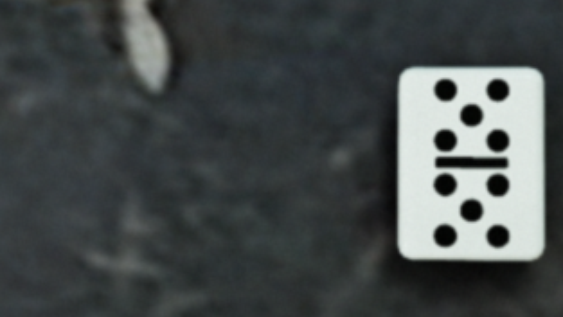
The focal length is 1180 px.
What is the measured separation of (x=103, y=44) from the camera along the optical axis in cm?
19.5

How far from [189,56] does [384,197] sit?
1.55 inches

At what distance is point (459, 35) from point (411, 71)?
0.056 feet

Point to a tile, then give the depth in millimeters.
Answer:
[445, 144], 175 millimeters

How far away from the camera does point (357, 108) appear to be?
190 mm

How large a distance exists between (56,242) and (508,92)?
0.08 metres

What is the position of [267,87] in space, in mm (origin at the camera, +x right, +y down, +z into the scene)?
(-2, -12, 192)

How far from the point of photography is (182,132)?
0.19 m

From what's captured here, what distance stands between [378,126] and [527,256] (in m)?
0.03

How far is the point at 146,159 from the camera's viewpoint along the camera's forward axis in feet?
0.63

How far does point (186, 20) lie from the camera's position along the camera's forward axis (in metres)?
0.19

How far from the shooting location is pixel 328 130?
191 millimetres

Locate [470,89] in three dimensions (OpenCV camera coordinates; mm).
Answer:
(28, -10, 175)

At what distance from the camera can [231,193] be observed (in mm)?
191

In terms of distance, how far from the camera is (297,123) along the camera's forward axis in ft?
0.63
